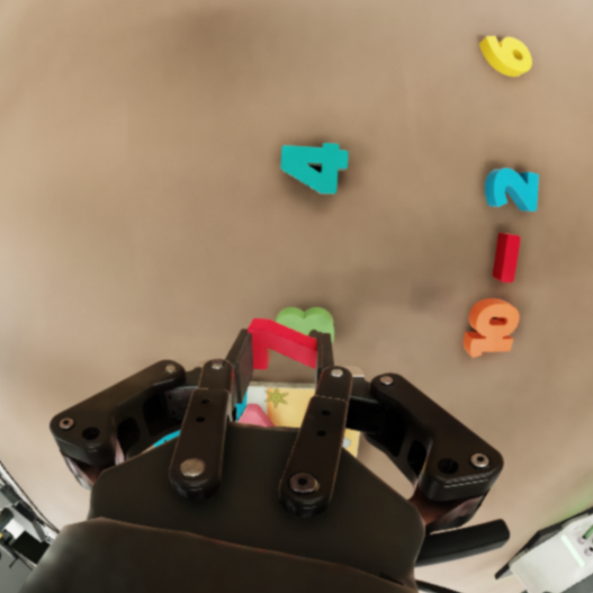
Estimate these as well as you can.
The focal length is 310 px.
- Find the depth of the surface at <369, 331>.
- about 20.3cm
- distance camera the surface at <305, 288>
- about 19.7cm
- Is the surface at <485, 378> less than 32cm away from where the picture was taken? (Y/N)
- Y
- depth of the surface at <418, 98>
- about 15.6cm
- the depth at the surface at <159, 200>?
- about 18.6cm
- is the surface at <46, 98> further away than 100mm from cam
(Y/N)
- Y
